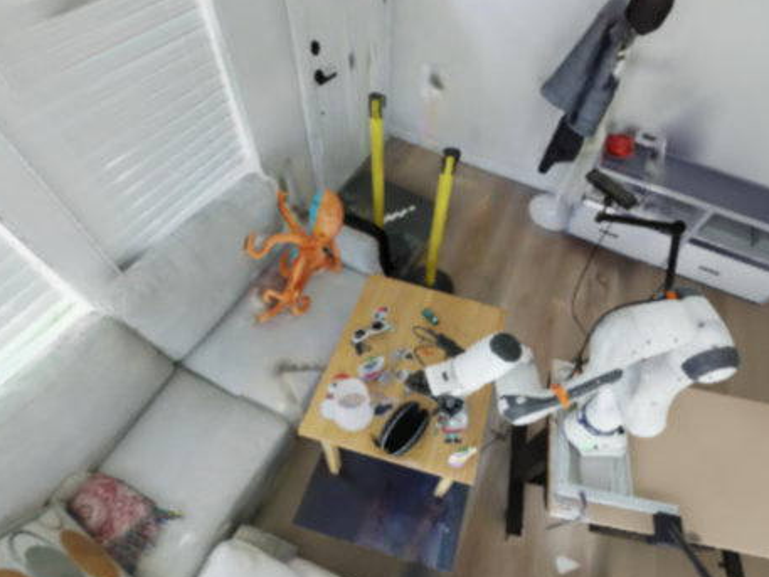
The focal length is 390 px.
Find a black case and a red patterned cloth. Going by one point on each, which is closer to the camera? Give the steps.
Black case: pixel (416, 424), depth ~ 113.9 cm
Red patterned cloth: pixel (90, 498), depth ~ 136.0 cm
Depths: 113.9 < 136.0
Closer to the camera: black case
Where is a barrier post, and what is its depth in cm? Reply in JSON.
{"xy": [377, 105], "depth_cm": 196.7}
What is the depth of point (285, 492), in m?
1.85
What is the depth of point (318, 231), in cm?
182.1
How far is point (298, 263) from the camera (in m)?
1.79
